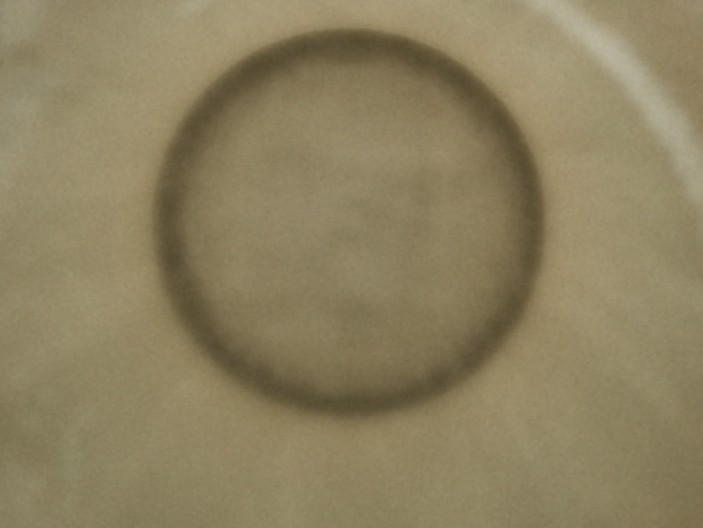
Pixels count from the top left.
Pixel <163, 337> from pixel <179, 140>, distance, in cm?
~2.7 cm

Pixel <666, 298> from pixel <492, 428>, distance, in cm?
~3.7 cm

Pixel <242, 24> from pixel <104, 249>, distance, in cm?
~3.2 cm

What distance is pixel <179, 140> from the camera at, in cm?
~15.6 cm

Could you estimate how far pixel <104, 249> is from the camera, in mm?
~140 mm

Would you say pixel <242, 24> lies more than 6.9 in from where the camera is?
No

